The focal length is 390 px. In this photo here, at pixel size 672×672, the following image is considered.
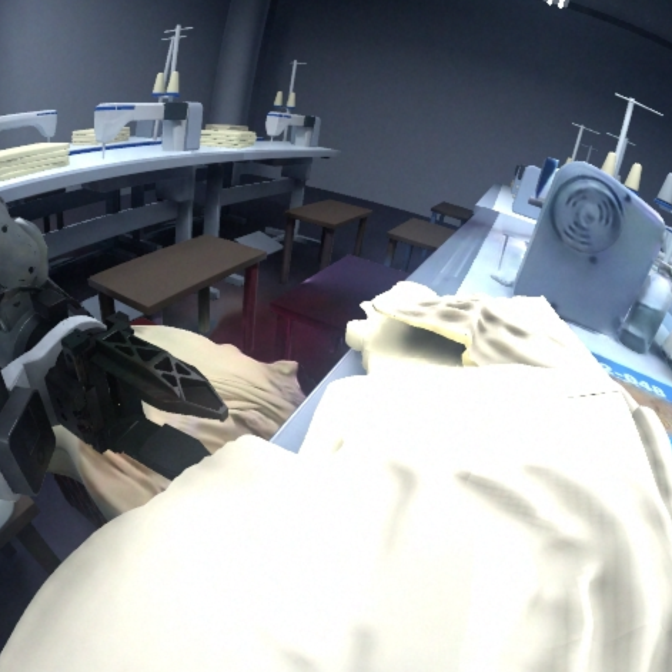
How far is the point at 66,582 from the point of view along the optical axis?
0.399ft

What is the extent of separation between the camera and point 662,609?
7.2cm

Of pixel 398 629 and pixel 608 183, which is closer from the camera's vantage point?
pixel 398 629

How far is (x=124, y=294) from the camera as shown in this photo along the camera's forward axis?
3.263 ft

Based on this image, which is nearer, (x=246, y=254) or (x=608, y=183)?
(x=608, y=183)

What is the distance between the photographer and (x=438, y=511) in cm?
14.1

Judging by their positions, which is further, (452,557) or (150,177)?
(150,177)

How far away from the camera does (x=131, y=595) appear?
0.115 metres

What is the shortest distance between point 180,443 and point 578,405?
0.738 ft

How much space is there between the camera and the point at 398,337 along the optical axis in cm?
33.2

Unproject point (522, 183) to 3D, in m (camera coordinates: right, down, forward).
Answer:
(0.775, -0.649, 1.423)

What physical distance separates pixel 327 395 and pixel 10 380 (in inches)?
7.37

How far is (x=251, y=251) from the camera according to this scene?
55.49 inches

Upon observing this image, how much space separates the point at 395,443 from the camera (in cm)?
19.6

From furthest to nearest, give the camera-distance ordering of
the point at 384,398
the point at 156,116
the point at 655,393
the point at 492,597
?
the point at 156,116 > the point at 655,393 > the point at 384,398 > the point at 492,597

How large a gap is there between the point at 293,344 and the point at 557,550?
1634 millimetres

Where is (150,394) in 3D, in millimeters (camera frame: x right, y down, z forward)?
(-83, 26, 160)

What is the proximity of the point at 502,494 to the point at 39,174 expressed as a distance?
140.7 cm

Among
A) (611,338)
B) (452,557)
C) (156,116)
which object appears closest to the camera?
(452,557)

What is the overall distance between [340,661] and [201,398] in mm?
123

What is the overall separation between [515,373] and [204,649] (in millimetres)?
237

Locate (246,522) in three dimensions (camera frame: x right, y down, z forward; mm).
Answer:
(-40, 80, 153)

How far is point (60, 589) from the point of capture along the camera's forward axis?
118 mm
